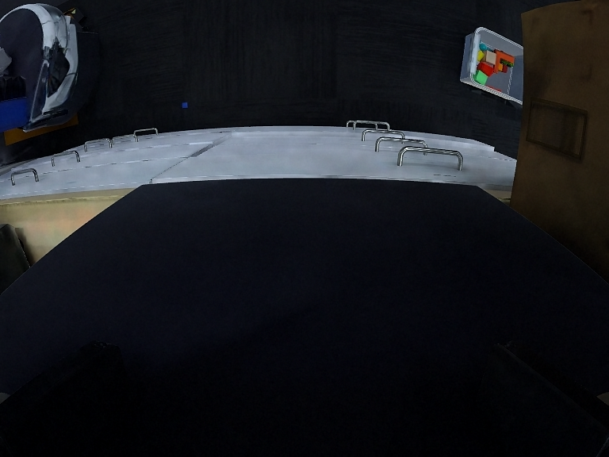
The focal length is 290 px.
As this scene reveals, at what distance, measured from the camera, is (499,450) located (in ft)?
0.133

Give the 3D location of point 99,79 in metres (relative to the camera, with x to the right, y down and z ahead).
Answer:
(-0.920, -0.667, 0.945)

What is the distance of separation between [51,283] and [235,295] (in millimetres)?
93

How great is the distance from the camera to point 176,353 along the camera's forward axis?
0.071 metres

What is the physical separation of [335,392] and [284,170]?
12.29 inches

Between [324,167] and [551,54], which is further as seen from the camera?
[324,167]

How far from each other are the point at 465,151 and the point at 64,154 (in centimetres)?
99.0

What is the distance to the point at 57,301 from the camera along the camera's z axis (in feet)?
0.280

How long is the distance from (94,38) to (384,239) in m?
1.415

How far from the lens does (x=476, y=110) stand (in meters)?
1.018

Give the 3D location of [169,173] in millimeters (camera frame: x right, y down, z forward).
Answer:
(-181, -74, 352)

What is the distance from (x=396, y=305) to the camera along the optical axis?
9.2cm

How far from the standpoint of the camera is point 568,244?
16.0cm

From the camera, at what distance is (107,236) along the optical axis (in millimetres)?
140

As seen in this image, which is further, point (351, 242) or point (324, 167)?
point (324, 167)

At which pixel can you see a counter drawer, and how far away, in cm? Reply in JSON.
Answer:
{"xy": [63, 165], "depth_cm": 50.7}

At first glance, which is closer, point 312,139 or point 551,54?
point 551,54

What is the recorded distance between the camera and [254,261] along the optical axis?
11.8 centimetres
